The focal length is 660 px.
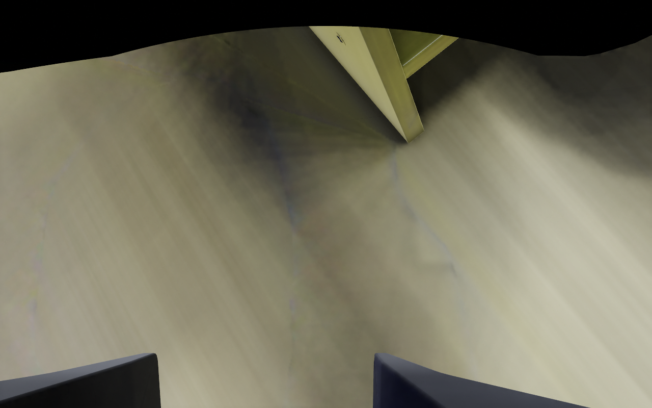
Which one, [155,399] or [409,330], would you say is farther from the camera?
[409,330]

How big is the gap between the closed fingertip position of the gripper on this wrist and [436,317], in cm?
15.3

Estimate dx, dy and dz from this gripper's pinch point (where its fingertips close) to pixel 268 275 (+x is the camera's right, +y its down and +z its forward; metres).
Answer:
(-0.014, -0.003, 0.167)

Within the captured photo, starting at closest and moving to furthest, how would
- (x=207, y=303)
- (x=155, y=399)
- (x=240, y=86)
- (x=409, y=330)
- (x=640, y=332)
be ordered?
(x=155, y=399) → (x=640, y=332) → (x=409, y=330) → (x=207, y=303) → (x=240, y=86)

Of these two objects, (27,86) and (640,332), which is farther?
(27,86)

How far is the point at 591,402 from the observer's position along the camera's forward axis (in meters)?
0.25

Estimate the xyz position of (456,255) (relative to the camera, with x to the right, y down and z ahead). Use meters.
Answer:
(0.054, 0.022, 0.276)

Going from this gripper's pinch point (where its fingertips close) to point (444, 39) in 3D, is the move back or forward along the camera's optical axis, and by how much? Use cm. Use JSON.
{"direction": "forward", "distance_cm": 11.3}

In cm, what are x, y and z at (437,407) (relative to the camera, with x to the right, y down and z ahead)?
(1.2, 2.1, 6.9)

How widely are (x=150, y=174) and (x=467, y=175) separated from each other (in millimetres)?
155

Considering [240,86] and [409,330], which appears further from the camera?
[240,86]

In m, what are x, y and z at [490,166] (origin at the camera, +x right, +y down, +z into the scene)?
(0.070, -0.016, 0.283)

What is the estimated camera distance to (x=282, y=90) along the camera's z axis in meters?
0.32

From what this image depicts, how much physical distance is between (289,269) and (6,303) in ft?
0.49

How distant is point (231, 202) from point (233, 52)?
80 millimetres

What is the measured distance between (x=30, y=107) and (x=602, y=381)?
313mm

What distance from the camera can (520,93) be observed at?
288 millimetres

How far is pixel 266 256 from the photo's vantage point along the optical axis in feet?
0.98

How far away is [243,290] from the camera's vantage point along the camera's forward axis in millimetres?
299

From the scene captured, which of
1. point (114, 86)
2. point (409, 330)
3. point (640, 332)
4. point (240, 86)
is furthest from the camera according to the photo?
point (114, 86)

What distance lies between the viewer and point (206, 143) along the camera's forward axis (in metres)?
0.33

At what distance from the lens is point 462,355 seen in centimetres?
26.4

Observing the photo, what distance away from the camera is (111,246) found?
0.33 metres

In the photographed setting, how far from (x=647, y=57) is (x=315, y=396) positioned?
19.8cm

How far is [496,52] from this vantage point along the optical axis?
296 mm

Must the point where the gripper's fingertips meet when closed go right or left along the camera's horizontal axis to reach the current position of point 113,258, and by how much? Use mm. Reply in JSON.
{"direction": "left", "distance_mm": 91}

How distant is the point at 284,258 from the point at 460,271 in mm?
77
